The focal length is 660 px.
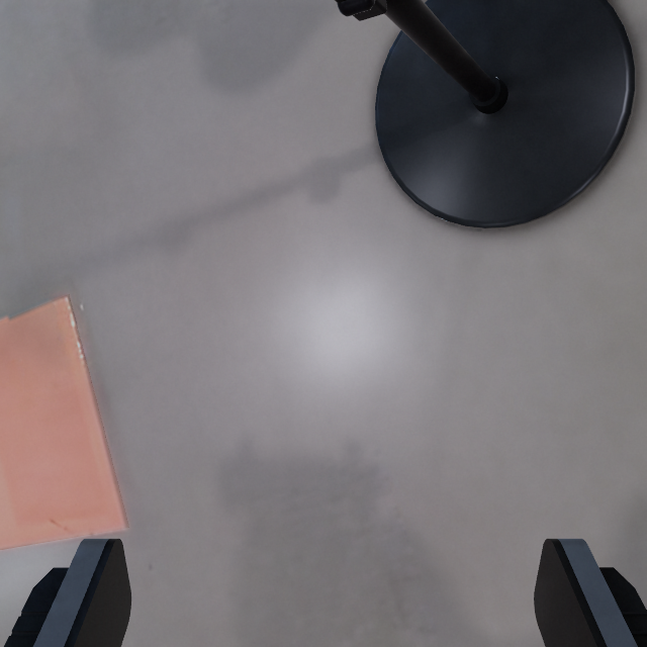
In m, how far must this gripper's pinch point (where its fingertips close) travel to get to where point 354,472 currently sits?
0.576

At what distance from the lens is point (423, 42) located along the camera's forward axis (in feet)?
1.354

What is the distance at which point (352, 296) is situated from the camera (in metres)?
0.688

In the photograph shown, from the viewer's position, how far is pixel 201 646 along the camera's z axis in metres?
0.824

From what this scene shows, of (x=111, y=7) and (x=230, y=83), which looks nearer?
(x=230, y=83)

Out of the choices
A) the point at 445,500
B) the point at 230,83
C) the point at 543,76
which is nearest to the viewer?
the point at 543,76

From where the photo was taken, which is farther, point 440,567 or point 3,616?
point 3,616

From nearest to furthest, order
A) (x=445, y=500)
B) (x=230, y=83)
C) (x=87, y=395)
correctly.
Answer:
(x=445, y=500) → (x=230, y=83) → (x=87, y=395)

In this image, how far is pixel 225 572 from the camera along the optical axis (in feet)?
2.611

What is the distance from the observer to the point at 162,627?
0.850 meters

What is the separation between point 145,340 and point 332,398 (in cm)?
26.3

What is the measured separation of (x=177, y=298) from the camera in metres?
0.791

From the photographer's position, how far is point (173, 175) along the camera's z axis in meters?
0.777

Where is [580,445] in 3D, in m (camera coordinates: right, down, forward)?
(0.234, 0.111, 0.600)

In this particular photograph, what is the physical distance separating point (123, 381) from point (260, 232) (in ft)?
0.913

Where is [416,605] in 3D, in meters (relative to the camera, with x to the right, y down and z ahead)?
(0.097, 0.294, 0.687)

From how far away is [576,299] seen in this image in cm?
59.0

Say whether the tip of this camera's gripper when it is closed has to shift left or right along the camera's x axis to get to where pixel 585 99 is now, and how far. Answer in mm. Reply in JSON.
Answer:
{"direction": "right", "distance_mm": 219}

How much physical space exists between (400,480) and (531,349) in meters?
0.192

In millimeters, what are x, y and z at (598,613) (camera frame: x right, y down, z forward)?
(47, 50, 113)

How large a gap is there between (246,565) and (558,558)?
713 millimetres

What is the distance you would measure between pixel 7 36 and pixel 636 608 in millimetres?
996

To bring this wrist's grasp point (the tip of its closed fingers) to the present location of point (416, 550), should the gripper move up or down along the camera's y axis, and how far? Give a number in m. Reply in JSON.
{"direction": "down", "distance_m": 0.187}

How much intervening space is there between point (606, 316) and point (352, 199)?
26.9cm

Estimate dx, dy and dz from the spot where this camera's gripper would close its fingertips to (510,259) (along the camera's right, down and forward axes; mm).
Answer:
(172, -108, 471)

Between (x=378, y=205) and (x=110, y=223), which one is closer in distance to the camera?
(x=378, y=205)

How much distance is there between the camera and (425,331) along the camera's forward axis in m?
0.656
